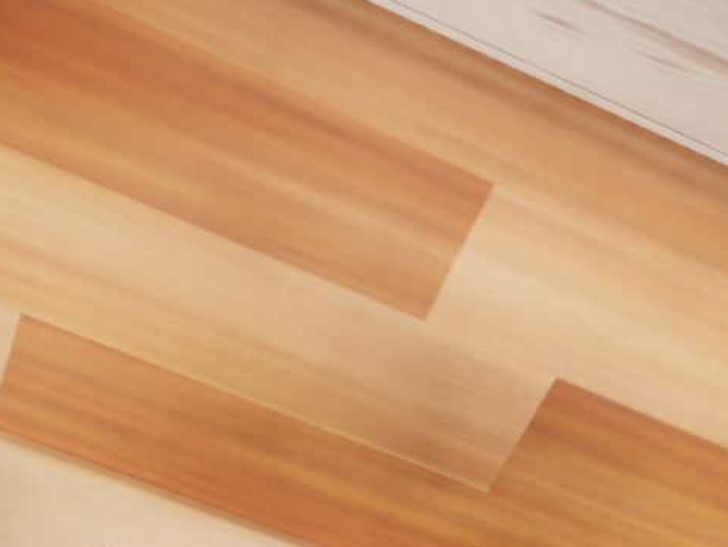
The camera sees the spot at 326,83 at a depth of 12 cm.
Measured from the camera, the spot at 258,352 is 14 cm away.
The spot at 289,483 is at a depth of 15 cm.
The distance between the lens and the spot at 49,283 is 13 cm.
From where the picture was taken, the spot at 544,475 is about 15 cm away.
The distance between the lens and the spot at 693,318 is 14 cm.
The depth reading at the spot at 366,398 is 14 cm.
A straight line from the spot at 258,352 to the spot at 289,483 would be 3 cm long.
